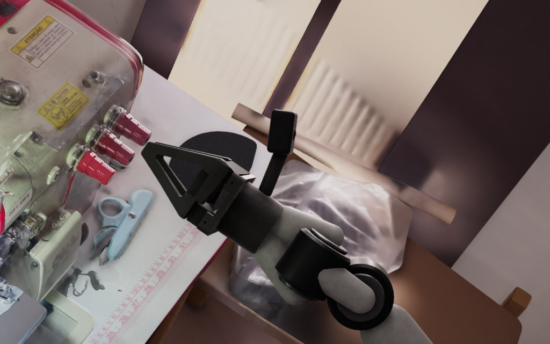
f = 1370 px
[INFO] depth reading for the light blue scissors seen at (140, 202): 5.1 ft.
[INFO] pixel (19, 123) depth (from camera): 4.2 ft.
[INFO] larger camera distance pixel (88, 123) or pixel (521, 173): Pixel (521, 173).
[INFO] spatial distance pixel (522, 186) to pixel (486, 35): 0.9 ft.
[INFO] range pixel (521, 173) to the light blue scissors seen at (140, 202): 2.4 ft.
